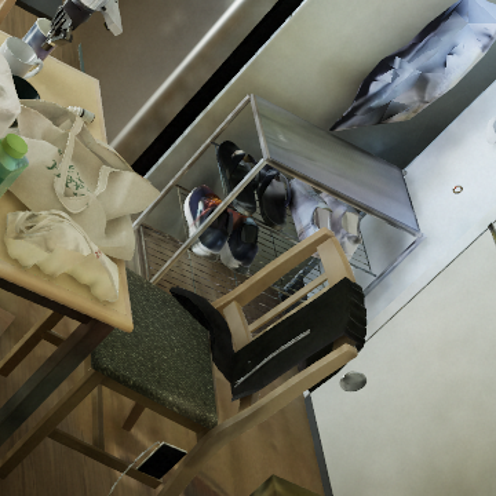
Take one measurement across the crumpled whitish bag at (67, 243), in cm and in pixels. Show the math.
Actual span ≈ 13.1 cm
Endpoints: (53, 277), (76, 223)
Span in pixels = √((76 − 53)² + (277 − 223)²) = 59 px
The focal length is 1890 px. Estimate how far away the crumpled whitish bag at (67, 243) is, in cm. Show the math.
Distance = focal length × actual span ÷ span in pixels = 1890 × 13.1 ÷ 59 = 419.6 cm
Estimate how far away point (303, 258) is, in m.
4.893
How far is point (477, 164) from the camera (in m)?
5.700
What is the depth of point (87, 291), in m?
4.204
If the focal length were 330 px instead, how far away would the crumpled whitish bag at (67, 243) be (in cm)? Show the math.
Distance = focal length × actual span ÷ span in pixels = 330 × 13.1 ÷ 59 = 73.3 cm
